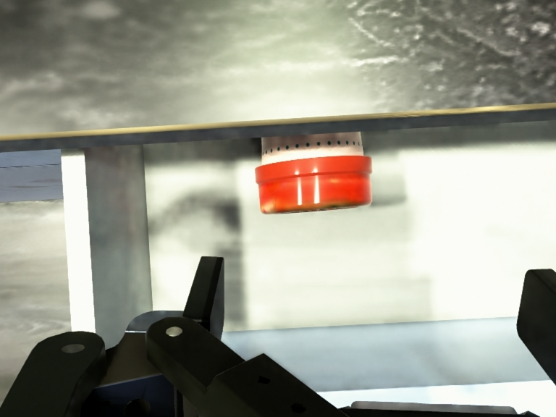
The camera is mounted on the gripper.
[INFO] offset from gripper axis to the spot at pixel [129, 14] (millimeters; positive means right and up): [-84, 79]
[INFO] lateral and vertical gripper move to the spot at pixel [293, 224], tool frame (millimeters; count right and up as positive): [-16, -61]
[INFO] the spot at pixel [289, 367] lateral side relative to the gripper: left
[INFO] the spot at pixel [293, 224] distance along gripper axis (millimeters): 210
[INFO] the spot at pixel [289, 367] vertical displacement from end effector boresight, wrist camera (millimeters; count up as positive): -99
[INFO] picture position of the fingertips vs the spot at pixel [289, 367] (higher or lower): higher
